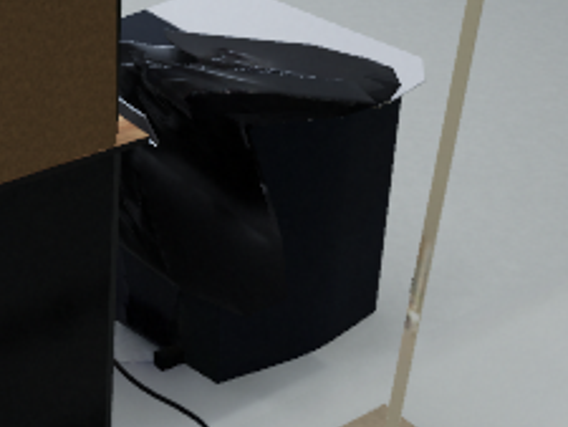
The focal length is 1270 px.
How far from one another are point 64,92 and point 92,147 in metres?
0.105

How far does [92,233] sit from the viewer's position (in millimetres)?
1741

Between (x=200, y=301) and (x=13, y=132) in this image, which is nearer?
(x=13, y=132)

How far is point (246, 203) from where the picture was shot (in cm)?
188.9

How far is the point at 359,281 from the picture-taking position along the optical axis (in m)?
2.274

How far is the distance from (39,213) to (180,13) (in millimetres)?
669

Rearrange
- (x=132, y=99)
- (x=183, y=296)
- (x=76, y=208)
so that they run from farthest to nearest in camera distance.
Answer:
(x=183, y=296)
(x=132, y=99)
(x=76, y=208)

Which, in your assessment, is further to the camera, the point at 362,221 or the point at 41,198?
the point at 362,221

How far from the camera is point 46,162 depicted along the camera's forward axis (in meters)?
1.624

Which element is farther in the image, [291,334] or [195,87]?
[291,334]

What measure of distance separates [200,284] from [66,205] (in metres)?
0.399

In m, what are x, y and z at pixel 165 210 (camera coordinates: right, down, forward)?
(-0.188, -0.004, 2.007)

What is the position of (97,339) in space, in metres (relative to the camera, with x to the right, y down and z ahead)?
(-0.274, 0.186, 1.849)

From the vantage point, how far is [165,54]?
196.8cm

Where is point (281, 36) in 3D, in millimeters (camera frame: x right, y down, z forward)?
(-4, -299, 2162)

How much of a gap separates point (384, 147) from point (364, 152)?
61 millimetres

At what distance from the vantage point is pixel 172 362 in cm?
215.0

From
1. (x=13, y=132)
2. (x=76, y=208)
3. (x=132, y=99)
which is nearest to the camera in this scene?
(x=13, y=132)

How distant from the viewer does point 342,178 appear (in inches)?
82.54

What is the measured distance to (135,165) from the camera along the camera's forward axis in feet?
6.605

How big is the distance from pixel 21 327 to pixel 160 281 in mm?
435

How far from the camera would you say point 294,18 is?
223.2cm

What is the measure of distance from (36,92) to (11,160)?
3.71 inches
